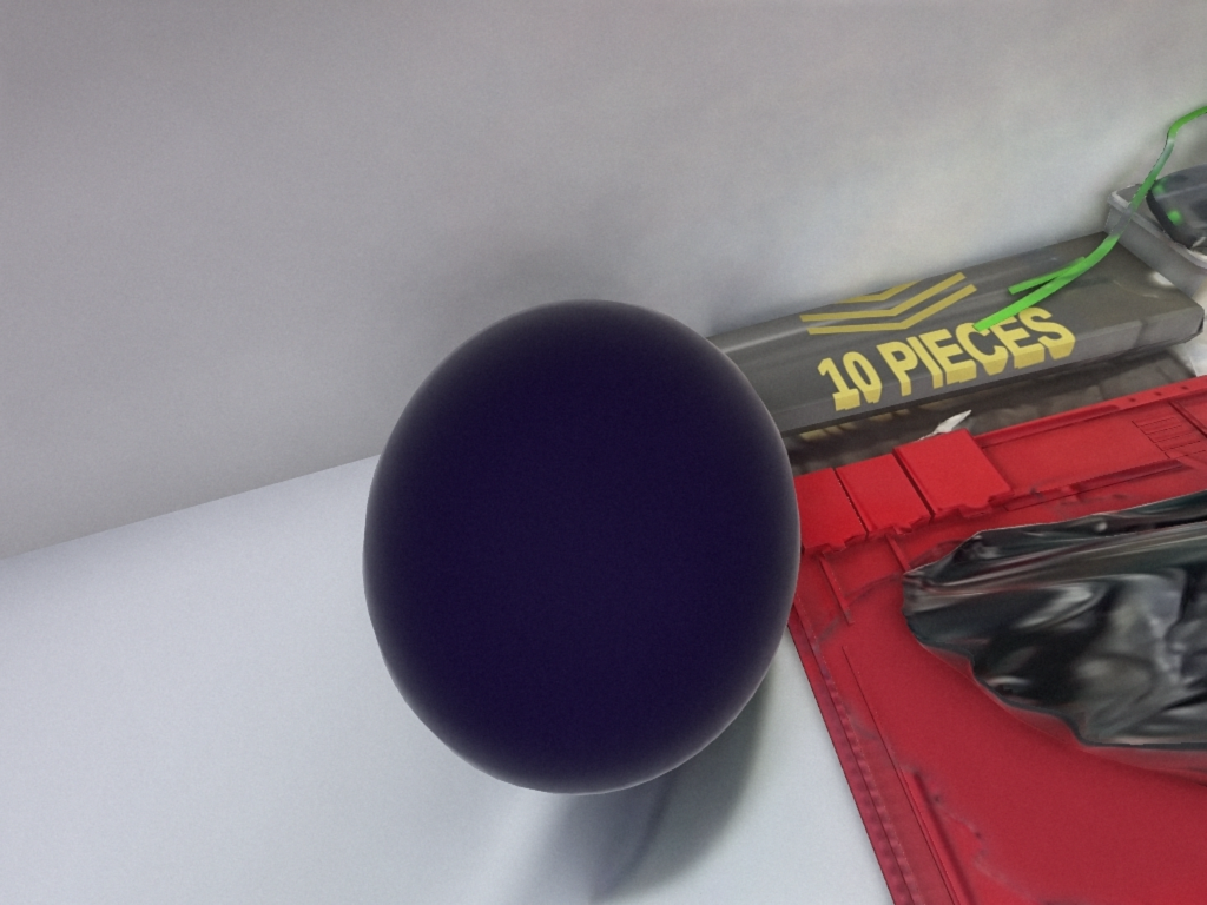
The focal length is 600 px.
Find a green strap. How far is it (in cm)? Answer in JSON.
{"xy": [1076, 269], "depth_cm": 43.8}
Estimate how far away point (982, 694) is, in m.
0.320
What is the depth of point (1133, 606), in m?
0.249
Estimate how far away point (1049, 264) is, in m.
0.466
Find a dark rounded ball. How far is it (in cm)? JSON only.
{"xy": [545, 457], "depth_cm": 24.0}
